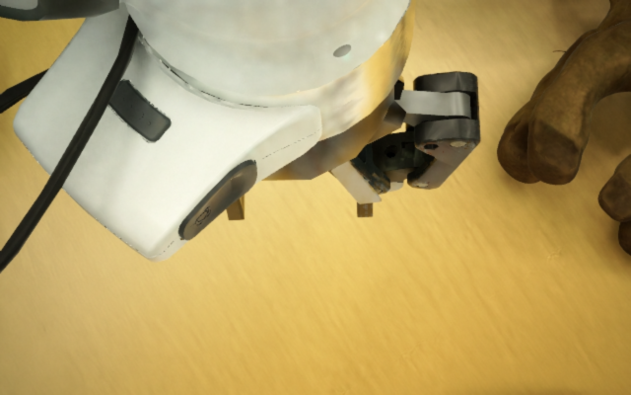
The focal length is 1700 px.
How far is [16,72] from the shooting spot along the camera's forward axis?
0.906m

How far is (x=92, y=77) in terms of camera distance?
0.510 meters

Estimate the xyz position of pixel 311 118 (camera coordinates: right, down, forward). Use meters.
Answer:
(-0.001, -0.023, 0.502)

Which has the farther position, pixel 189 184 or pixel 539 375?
pixel 539 375

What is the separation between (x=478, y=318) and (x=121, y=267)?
0.603ft

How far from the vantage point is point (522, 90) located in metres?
0.897

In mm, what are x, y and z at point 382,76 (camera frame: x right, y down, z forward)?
(20, -37, 514)

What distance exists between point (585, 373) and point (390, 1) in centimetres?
40.7

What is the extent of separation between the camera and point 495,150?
0.886 m

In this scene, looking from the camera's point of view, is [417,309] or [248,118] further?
[417,309]

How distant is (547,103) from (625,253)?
0.307 ft

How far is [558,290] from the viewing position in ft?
2.822

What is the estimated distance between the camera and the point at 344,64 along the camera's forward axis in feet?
1.586

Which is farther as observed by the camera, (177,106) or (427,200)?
(427,200)

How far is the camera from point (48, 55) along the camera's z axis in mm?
909

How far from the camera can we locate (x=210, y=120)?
500mm

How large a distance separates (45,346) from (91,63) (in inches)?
14.60

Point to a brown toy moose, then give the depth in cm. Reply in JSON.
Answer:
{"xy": [557, 150], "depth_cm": 82.5}
